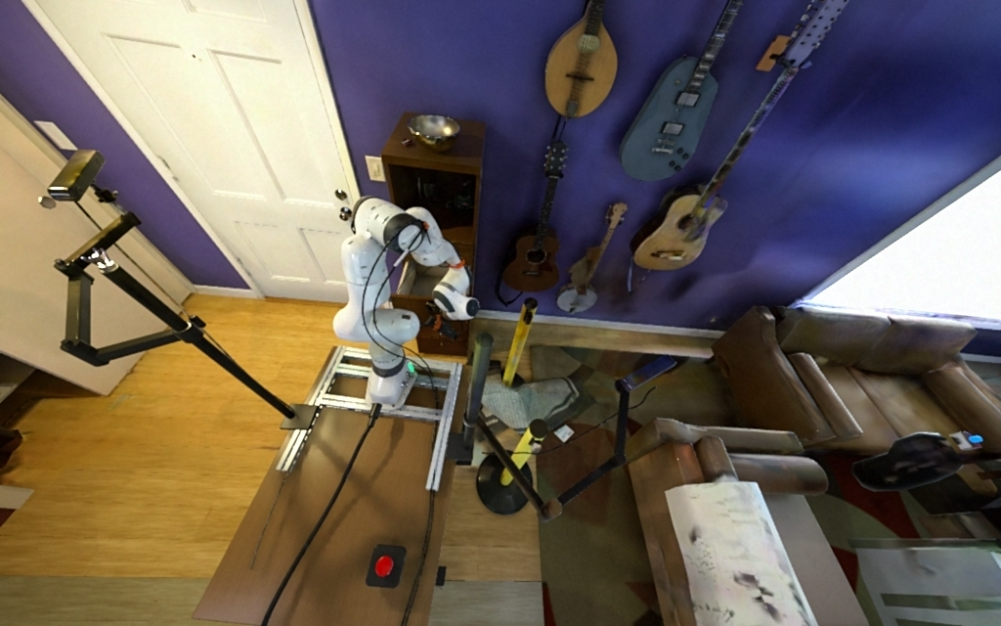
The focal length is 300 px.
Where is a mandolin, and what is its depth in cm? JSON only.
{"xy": [570, 93], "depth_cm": 118.2}
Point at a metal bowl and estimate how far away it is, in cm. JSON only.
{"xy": [438, 135], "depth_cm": 119.9}
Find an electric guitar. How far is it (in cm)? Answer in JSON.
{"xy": [688, 99], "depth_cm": 115.3}
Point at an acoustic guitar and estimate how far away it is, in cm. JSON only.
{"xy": [538, 270], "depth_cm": 187.4}
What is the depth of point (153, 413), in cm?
181.3
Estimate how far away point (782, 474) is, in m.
1.430
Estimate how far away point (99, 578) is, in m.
1.376
